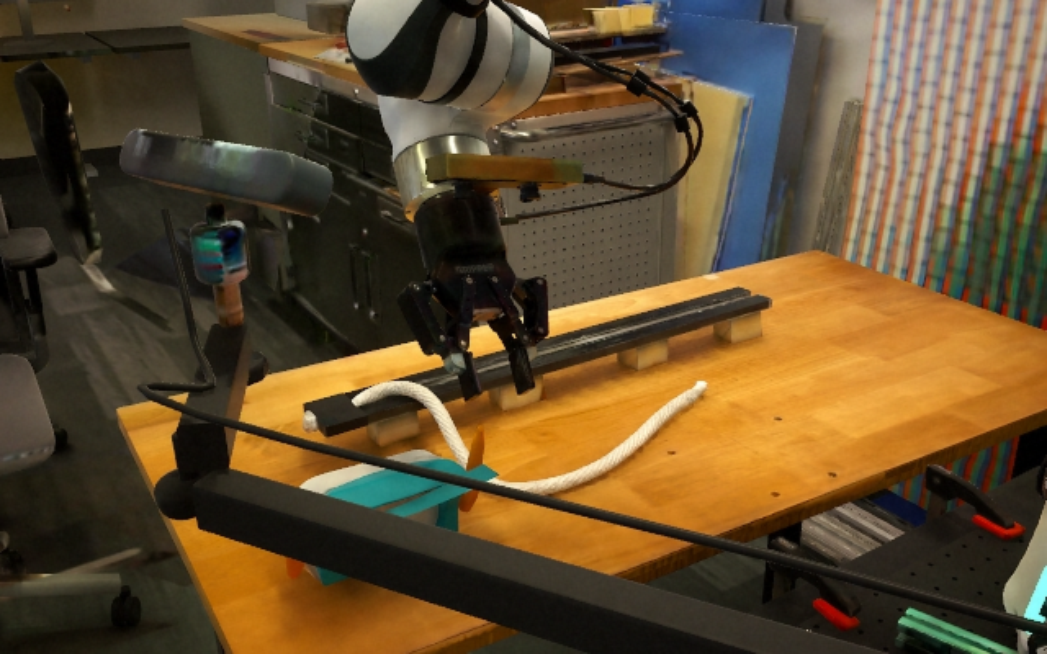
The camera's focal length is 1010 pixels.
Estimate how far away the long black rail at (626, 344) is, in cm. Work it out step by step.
Real span ~ 7.0 cm
Endpoints: (619, 319), (633, 369)
Span in pixels = sqrt((633 - 619)**2 + (369 - 319)**2) = 52 px
Distance = focal length * real span / span in pixels = 1010 * 7.0 / 52 = 136.0 cm
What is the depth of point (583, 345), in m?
1.284
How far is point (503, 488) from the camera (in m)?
0.434
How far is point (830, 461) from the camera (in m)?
1.121
